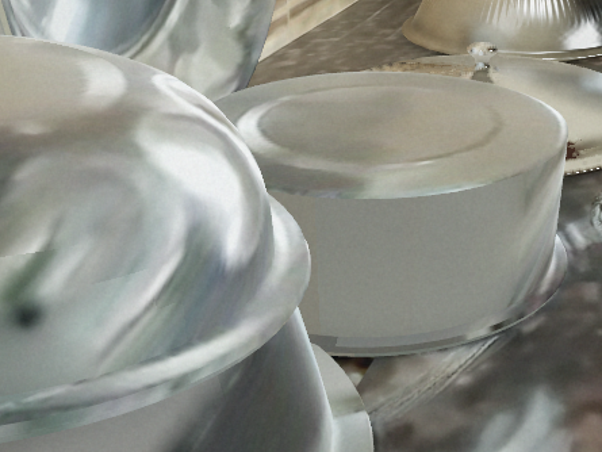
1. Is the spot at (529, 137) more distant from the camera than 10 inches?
yes
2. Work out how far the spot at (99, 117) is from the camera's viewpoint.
~9.6 inches
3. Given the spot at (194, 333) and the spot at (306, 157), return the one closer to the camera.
the spot at (194, 333)
